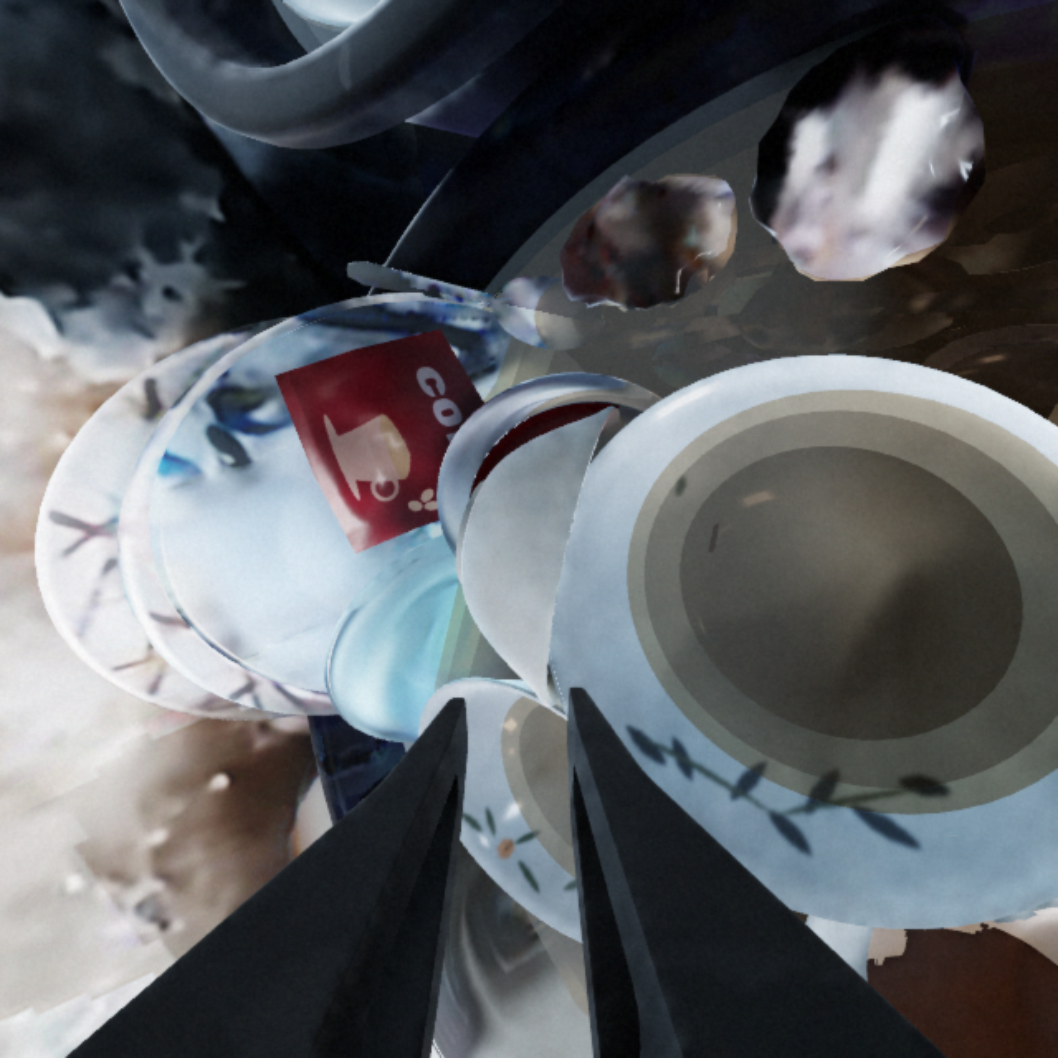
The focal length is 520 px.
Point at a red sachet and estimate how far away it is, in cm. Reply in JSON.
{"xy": [400, 400], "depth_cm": 20.0}
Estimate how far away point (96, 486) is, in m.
0.193
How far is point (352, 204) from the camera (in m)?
0.378
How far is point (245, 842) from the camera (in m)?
0.339
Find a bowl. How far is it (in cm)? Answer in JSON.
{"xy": [519, 567], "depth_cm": 14.1}
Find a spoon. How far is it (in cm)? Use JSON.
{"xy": [518, 308], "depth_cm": 20.1}
